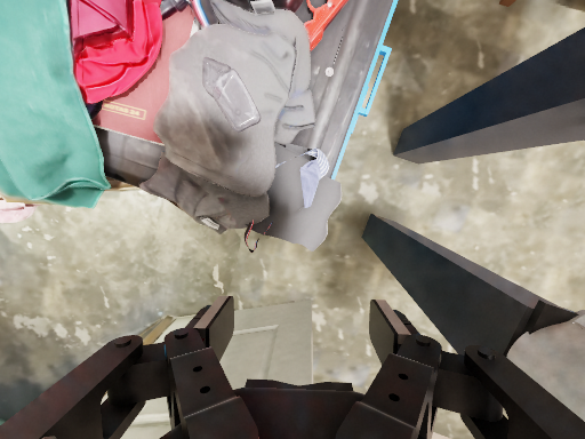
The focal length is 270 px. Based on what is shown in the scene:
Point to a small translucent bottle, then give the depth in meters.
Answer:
[230, 82], 0.290 meters

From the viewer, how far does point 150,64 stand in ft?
1.110

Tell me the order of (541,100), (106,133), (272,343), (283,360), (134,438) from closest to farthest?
(106,133) → (541,100) → (134,438) → (283,360) → (272,343)

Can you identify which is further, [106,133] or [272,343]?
[272,343]

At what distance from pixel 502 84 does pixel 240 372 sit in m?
1.210

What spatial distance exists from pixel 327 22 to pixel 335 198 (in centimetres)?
22.4

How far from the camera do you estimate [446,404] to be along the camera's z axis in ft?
0.299

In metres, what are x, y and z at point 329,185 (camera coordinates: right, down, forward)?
(0.052, -0.048, 0.384)

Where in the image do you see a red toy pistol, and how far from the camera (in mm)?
(319, 28), 343 mm

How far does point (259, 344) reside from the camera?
119.8 centimetres

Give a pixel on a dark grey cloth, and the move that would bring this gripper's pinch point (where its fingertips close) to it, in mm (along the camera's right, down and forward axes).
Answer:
(189, 169), offset (-127, -110, 176)

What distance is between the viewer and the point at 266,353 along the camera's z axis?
1133mm

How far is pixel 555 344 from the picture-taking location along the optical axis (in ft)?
1.177

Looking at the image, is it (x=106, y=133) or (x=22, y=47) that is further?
(x=106, y=133)

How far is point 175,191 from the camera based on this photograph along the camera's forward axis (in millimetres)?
383

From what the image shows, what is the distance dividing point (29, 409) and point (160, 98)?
1.230 ft

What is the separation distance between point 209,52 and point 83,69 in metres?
0.152

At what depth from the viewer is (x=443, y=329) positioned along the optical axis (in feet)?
1.821

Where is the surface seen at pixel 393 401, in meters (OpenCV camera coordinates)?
(0.024, 0.043, 0.064)

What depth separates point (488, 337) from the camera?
1.445ft
